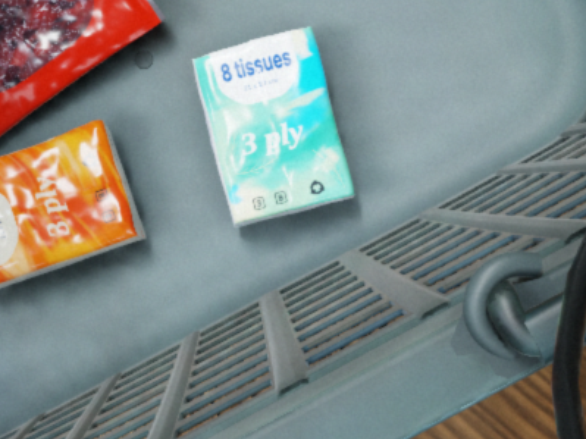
<question>How far from the camera would you say the teal tissue pack at (x=269, y=172) is?</question>
<answer>458 millimetres</answer>
<question>Looking at this photo, what's the depth of the spot at (x=461, y=9)?</question>
<answer>488 millimetres</answer>
<question>The spot at (x=433, y=41) closer than the spot at (x=436, y=401)?</question>
<answer>no</answer>
<question>Hey, which is nearer the camera, the orange tissue pack at (x=55, y=218) or the spot at (x=284, y=332)?</question>
<answer>the spot at (x=284, y=332)</answer>
